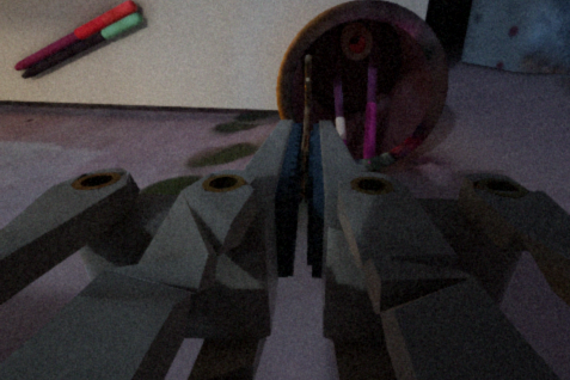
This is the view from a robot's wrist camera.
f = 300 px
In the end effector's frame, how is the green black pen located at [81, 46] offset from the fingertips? 23.4 centimeters to the left, then 3.2 centimeters up, then 23.1 centimeters forward
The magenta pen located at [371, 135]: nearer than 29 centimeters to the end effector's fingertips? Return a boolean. True
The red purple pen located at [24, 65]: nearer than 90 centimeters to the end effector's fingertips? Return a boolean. True
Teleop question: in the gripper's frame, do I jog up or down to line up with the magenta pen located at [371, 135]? Down
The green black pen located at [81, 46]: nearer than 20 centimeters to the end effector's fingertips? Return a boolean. False
